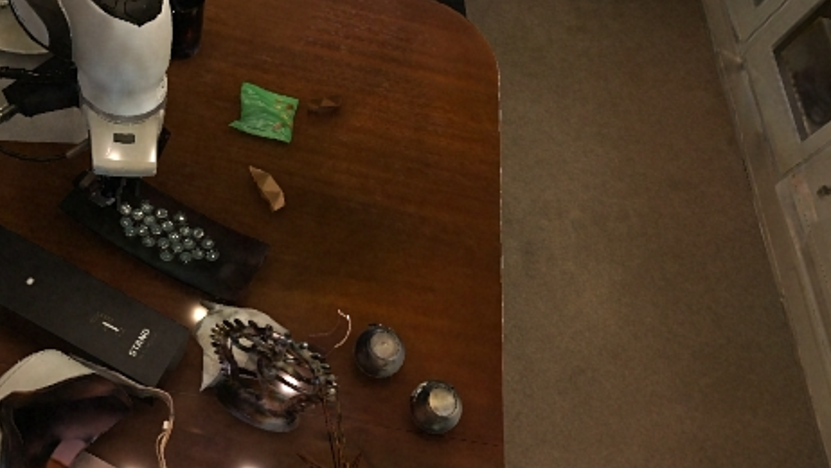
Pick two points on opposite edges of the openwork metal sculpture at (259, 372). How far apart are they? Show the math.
Physical span ~ 13.4 cm
Opposite edges: (210, 343), (314, 405)
Span in pixels = sqrt((314 - 210)**2 + (405 - 343)**2) = 121 px
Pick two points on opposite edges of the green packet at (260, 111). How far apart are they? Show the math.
Physical span ~ 8.0 cm
Opposite edges: (241, 105), (293, 122)
Span in pixels = sqrt((293 - 241)**2 + (122 - 105)**2) = 55 px
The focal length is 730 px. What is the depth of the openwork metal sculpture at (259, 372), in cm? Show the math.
Distance from the camera = focal length * physical span / span in pixels = 730 * 13.4 / 121 = 80.8 cm
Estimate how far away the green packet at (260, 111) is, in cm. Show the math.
Distance from the camera = focal length * physical span / span in pixels = 730 * 8.0 / 55 = 106.2 cm
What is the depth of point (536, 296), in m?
2.035
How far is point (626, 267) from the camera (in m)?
2.147
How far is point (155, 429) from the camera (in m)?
0.858
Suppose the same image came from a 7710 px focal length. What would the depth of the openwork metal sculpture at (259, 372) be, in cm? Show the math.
Distance from the camera = focal length * physical span / span in pixels = 7710 * 13.4 / 121 = 853.8 cm
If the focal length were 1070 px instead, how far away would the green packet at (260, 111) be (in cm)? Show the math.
Distance from the camera = focal length * physical span / span in pixels = 1070 * 8.0 / 55 = 155.6 cm
